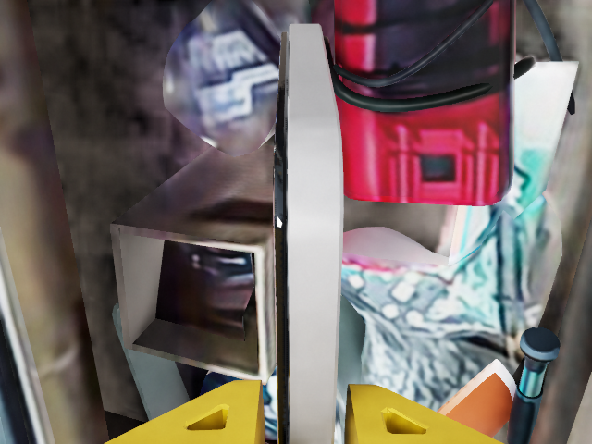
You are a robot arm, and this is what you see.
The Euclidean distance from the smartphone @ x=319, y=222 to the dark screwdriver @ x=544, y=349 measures 26.1 cm.
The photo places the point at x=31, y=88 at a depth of 14.3 cm.
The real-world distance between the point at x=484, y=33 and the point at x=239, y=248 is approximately 12.5 cm.
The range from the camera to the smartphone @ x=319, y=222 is 6.3 cm.
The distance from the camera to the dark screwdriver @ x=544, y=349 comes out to 29.0 cm.
